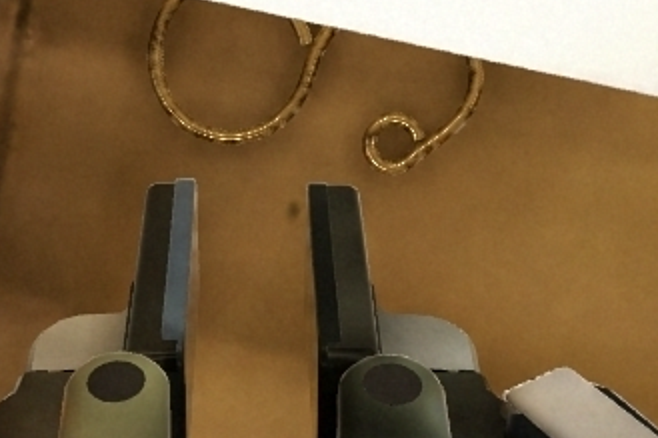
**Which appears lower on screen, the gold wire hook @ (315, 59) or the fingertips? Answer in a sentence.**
The fingertips are lower in the picture.

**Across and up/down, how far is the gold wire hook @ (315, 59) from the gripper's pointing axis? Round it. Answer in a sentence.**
To center the gold wire hook @ (315, 59) on the tool axis, the gripper moves 1 centimeter to the right and 1 centimeter down.

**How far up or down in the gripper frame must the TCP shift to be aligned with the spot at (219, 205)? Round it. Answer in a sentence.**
For the arm to point straight at the spot at (219, 205), its up/down shift in the gripper's own frame is 4 centimeters down.

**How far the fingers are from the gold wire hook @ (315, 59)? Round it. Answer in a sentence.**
From the end effector fingertips to the gold wire hook @ (315, 59) it is 8 centimeters.

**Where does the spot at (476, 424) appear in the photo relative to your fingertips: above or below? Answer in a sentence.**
In the photo, the spot at (476, 424) is below the fingertips.

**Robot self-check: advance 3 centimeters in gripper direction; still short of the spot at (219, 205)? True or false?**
True.

